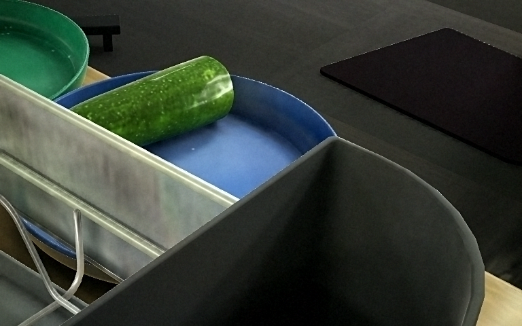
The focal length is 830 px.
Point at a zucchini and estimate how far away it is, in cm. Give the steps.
Location: (156, 108)
Opposite edges: (143, 77), (166, 138)
Size in pixels = sqrt((166 - 143)^2 + (138 - 77)^2) = 65 px
Actual size ≈ 3.8 cm
Depth = focal length * actual size / size in pixels = 830 * 3.8 / 65 = 48.5 cm
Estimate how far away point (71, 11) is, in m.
2.36
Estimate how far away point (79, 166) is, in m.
0.31
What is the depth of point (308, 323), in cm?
24.9
